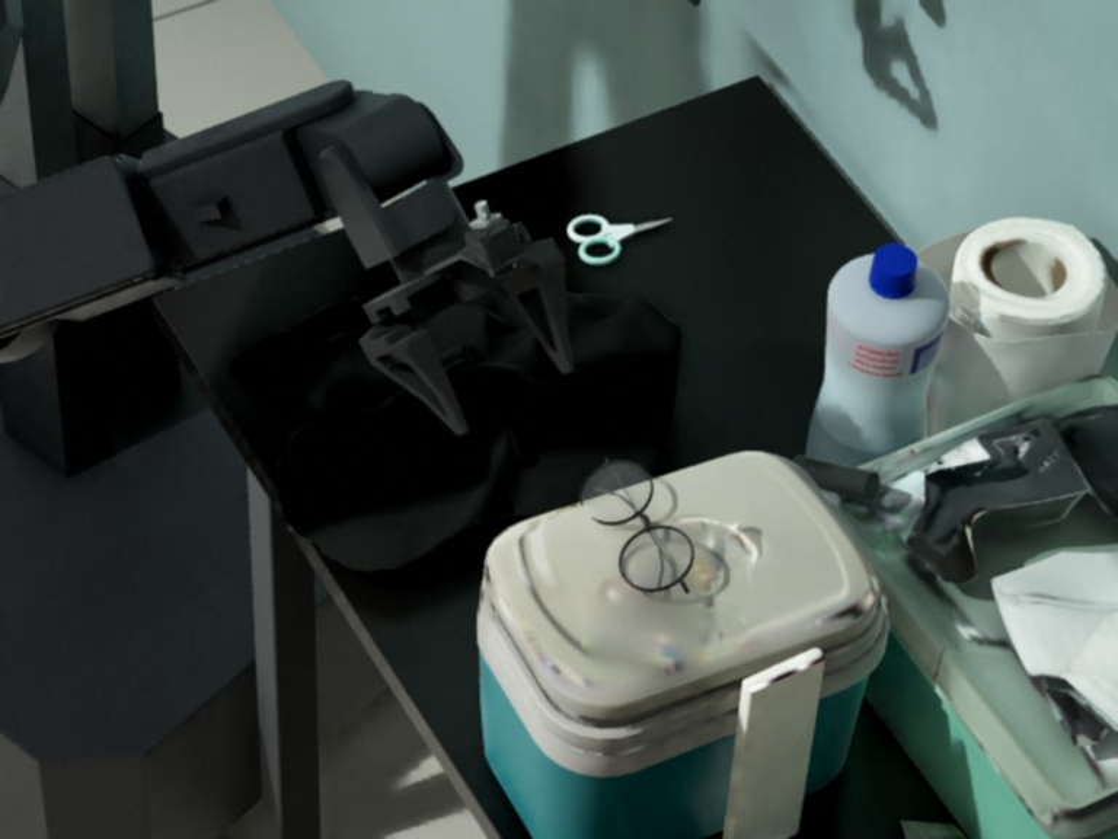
Width of the blue bottle cap greater than 0.07 m? Format: JSON
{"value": false}

At what distance from the camera does the crumpled black plastic bag near (1043, 493) appear? Report lengths in m. Format: JSON
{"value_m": 2.36}

